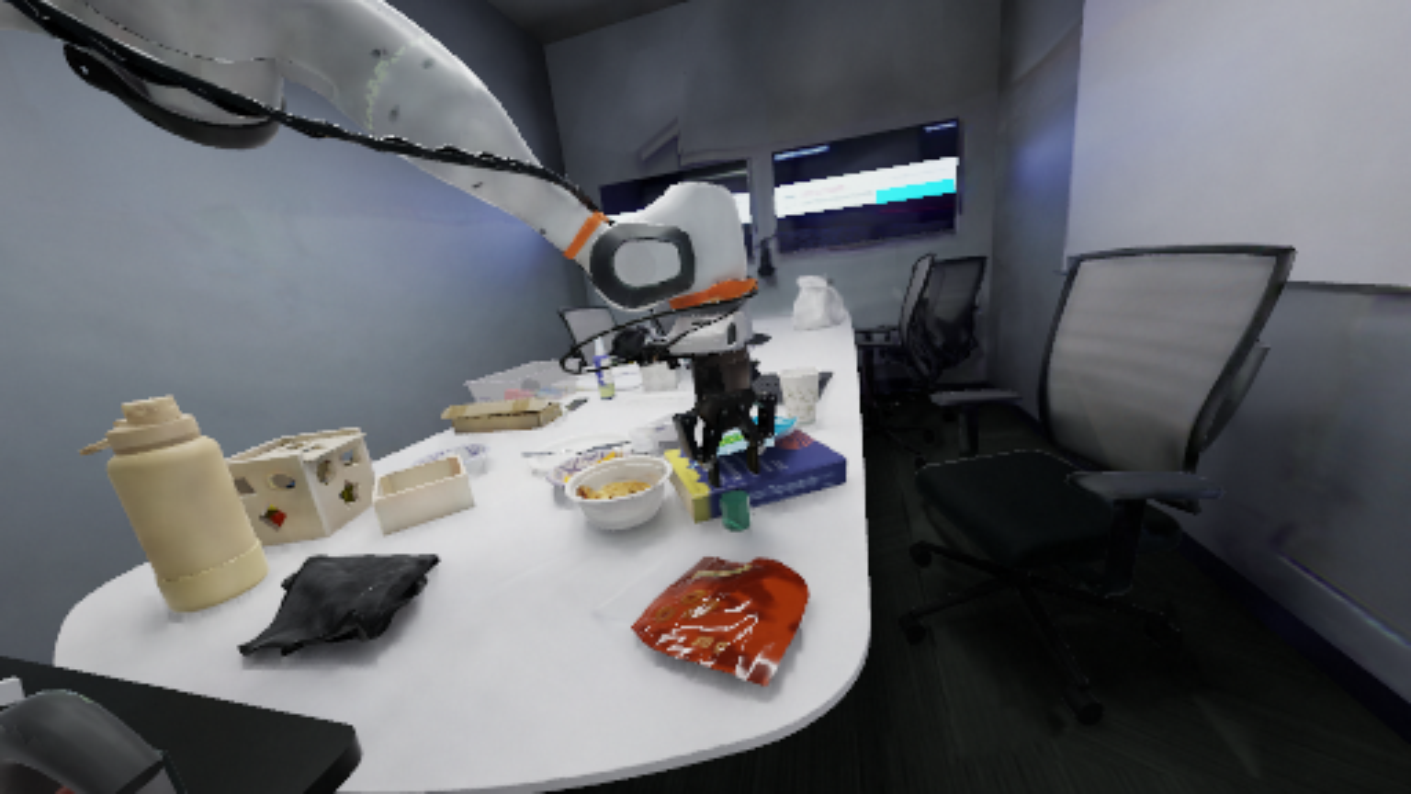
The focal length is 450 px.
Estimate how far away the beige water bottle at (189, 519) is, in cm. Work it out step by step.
True span ≈ 20.8 cm
Edge pixels: (156, 444), (226, 600)
Apparent span = √((226 − 156)² + (600 − 444)²) = 171 px
Distance from the camera = focal length × true span ÷ apparent span = 450 × 20.8 ÷ 171 = 54.7 cm
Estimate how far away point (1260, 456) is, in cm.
122.6
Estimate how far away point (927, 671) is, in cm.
121.3
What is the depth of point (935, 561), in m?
1.647
